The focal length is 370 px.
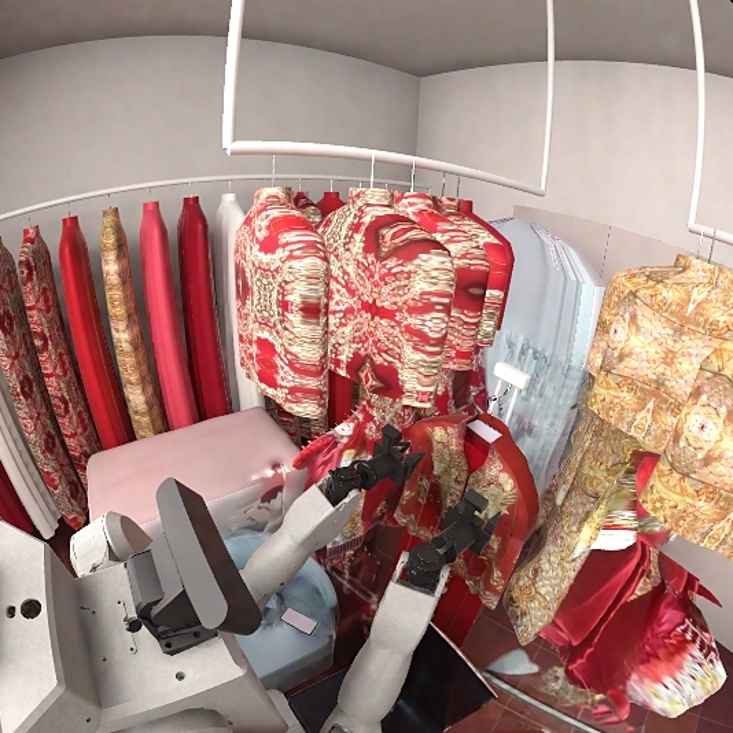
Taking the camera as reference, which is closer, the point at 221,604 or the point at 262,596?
the point at 221,604

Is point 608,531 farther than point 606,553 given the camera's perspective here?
No

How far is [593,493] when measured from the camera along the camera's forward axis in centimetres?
64.8

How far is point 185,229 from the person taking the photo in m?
1.43

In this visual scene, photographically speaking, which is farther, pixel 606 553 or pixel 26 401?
pixel 26 401

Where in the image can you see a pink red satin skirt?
[328, 453]

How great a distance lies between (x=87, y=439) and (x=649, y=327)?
2.08 metres

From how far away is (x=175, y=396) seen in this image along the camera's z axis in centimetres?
158.1

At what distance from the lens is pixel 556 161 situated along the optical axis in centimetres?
175.2

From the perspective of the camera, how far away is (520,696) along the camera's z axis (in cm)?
112.7

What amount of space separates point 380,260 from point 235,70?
462 mm

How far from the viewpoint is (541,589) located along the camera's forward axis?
2.557 ft

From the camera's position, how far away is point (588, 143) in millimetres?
1559

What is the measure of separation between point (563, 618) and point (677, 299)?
2.584 ft

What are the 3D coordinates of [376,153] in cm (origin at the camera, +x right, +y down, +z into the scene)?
(2.5, -47.2, 73.7)

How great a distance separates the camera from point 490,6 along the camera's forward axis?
1073mm

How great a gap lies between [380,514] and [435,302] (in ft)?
2.65

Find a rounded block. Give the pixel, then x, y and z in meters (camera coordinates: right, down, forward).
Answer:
(508, 375), at (0.324, 0.017, 0.812)

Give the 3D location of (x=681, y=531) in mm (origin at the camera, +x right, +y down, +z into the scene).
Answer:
(501, 246, 400)
